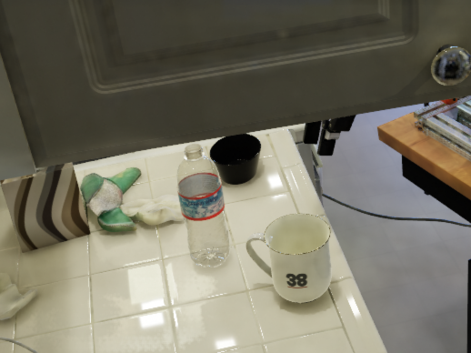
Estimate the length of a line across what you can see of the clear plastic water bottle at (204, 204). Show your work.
Physical size ≈ 6.2 cm
Opposite edges: (181, 208), (224, 202)
Size in the image = √((224 − 181)² + (208 − 202)²) = 43 px
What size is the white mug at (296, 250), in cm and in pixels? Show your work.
Physical size ≈ 11.7 cm
Opposite edges: (274, 221), (326, 289)
Size in the image = √((326 − 274)² + (289 − 221)²) = 86 px
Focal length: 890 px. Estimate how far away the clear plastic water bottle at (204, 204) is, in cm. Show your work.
Depth = focal length × physical size / size in the image = 890 × 6.2 / 43 = 128.3 cm
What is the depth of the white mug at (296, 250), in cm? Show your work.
Depth = focal length × physical size / size in the image = 890 × 11.7 / 86 = 121.1 cm
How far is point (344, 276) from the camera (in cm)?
126.4
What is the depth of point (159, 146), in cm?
72.5
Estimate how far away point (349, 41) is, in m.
0.69
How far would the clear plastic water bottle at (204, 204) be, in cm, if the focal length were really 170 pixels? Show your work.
Depth = focal length × physical size / size in the image = 170 × 6.2 / 43 = 24.5 cm
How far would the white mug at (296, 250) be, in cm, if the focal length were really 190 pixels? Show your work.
Depth = focal length × physical size / size in the image = 190 × 11.7 / 86 = 25.8 cm
